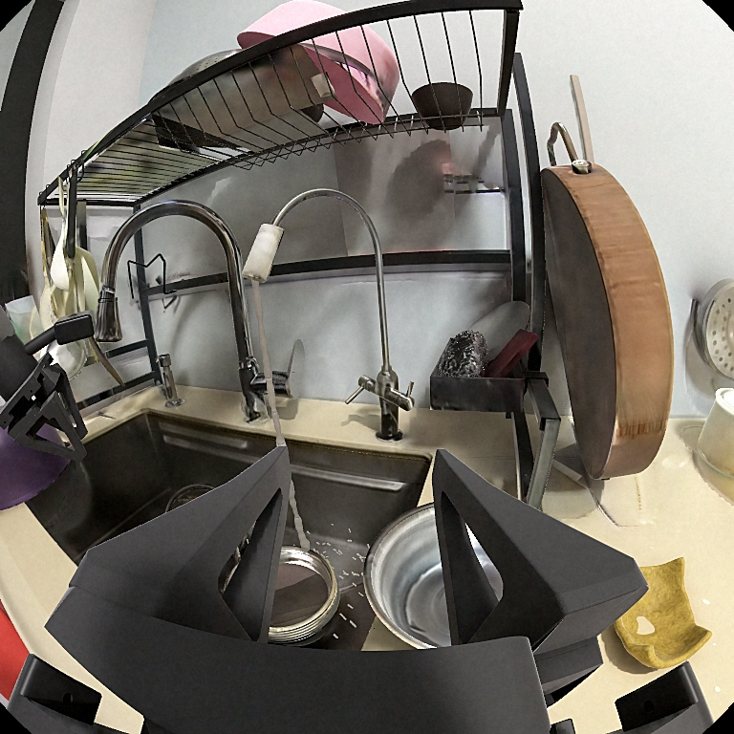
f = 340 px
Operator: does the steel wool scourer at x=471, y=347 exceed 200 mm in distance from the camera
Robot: Yes.
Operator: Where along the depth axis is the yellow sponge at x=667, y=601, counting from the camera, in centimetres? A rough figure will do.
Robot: 15 cm.
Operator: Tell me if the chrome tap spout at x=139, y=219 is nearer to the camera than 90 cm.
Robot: Yes.
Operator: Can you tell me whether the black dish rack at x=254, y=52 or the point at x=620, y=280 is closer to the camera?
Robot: The point at x=620, y=280.
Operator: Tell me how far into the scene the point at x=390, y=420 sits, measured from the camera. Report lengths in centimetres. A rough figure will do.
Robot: 48 cm.
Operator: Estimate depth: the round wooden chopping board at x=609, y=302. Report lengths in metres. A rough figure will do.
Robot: 0.17 m.
